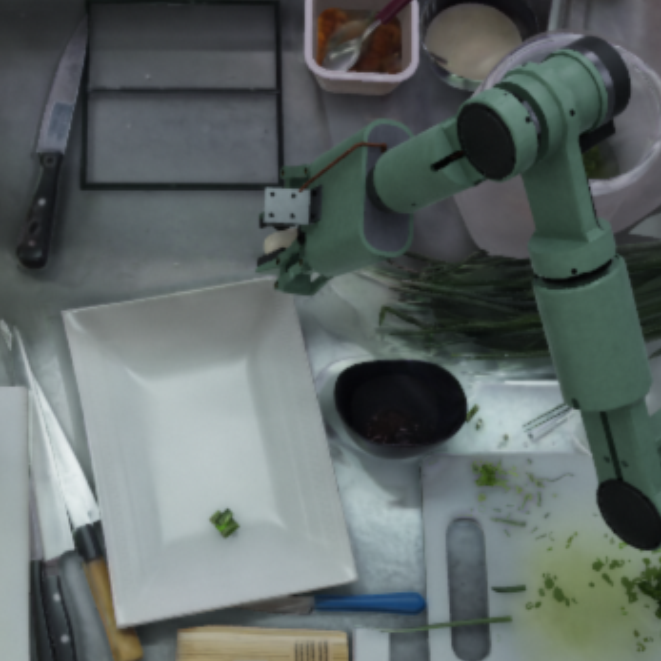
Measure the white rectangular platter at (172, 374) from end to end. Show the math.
Physical span ~ 29.7 cm
Edge pixels: (182, 291), (237, 605)
Span in the image = sqrt((237 - 182)**2 + (605 - 291)**2) = 319 px
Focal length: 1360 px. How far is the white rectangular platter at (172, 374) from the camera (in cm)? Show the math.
Depth = focal length * physical span / span in the image = 1360 * 29.7 / 319 = 126.6 cm
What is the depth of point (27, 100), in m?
1.35
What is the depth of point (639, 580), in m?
1.21
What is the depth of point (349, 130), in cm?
134.8
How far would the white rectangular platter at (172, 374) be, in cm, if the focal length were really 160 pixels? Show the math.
Depth = focal length * physical span / span in the image = 160 * 29.7 / 319 = 14.9 cm
